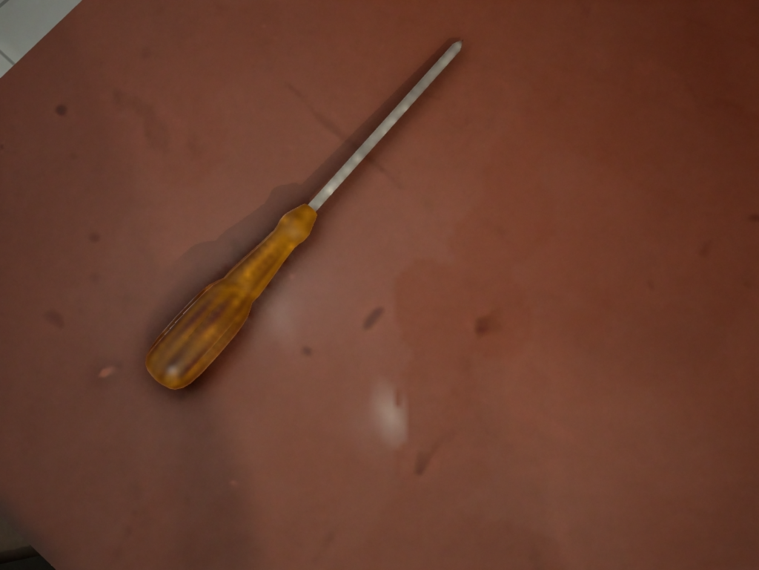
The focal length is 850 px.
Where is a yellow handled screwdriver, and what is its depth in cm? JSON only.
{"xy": [196, 319], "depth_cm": 36.1}
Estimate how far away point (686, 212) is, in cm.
40.0
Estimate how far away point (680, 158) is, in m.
0.408
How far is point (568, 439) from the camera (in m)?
0.371
